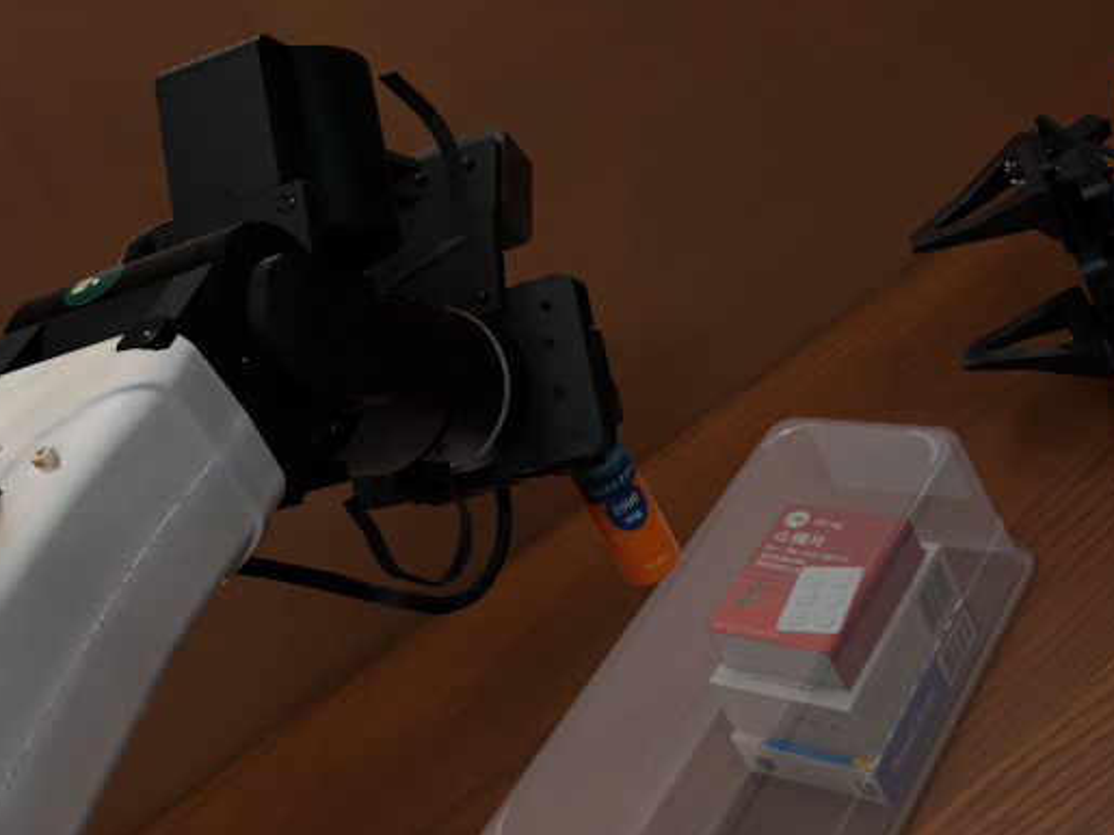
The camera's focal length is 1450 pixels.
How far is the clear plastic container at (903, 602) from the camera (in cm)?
66.5
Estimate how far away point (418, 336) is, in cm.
44.5
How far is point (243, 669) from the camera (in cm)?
88.5
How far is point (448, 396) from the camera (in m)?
0.455
